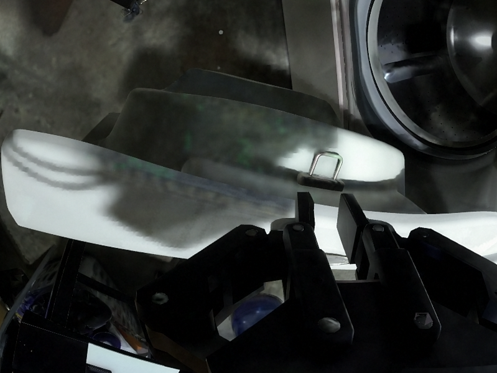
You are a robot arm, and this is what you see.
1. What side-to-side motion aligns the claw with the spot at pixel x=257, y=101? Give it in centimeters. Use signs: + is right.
-6.1
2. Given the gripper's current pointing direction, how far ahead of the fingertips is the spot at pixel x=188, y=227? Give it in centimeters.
4.0
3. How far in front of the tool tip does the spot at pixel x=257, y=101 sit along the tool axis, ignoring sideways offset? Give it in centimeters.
38.0
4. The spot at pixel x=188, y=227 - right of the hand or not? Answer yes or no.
no
